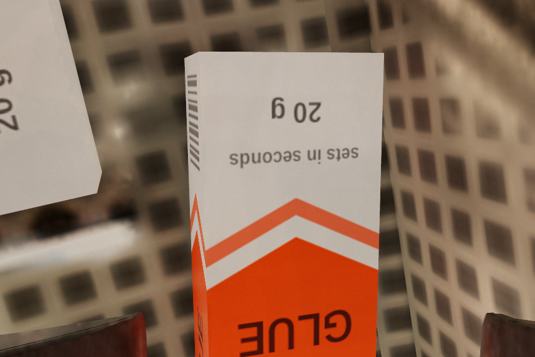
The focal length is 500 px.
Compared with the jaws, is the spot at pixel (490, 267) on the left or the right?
right

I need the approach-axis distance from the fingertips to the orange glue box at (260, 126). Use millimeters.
24 millimeters

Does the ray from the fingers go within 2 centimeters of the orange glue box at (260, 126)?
no

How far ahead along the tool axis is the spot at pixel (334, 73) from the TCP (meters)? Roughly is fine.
0.03 meters

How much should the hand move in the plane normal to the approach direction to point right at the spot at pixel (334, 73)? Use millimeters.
7 millimeters to the right, 44 millimeters up

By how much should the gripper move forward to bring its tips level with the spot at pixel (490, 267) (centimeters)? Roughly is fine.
2 centimeters

